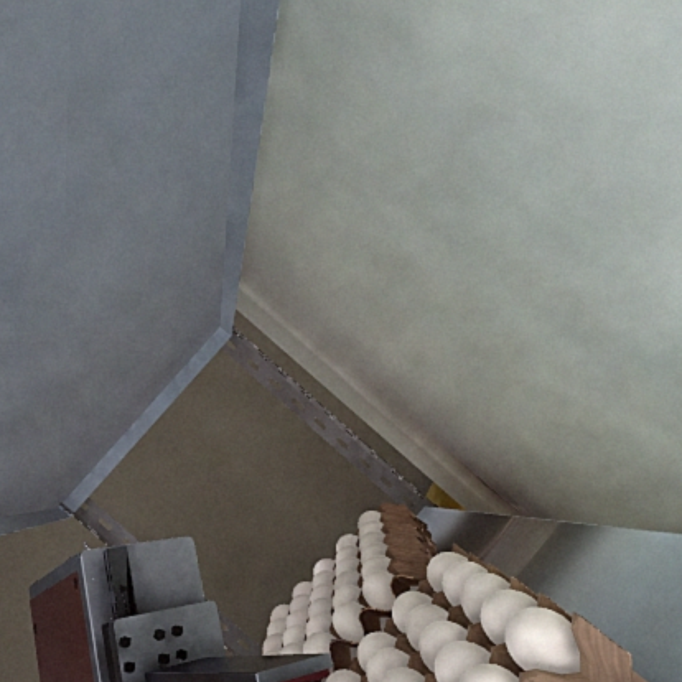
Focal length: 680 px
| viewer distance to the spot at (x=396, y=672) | 19.5 inches |
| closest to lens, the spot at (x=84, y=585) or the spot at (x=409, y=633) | the spot at (x=84, y=585) |
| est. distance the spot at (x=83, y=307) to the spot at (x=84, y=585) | 13.3 inches |
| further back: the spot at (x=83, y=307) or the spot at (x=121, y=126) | the spot at (x=83, y=307) |
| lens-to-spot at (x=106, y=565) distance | 8.8 inches |
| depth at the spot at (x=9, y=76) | 10.8 inches |
